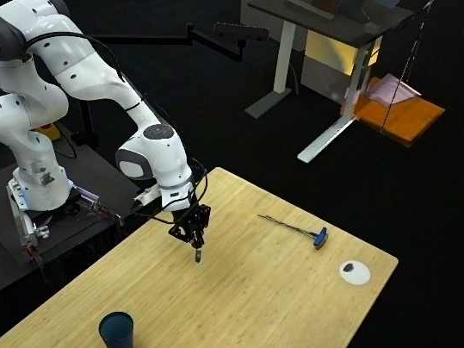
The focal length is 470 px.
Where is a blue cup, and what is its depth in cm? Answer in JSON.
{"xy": [120, 322], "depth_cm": 122.8}
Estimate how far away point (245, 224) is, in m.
1.625
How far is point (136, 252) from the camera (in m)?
1.509
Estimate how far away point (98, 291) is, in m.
1.392
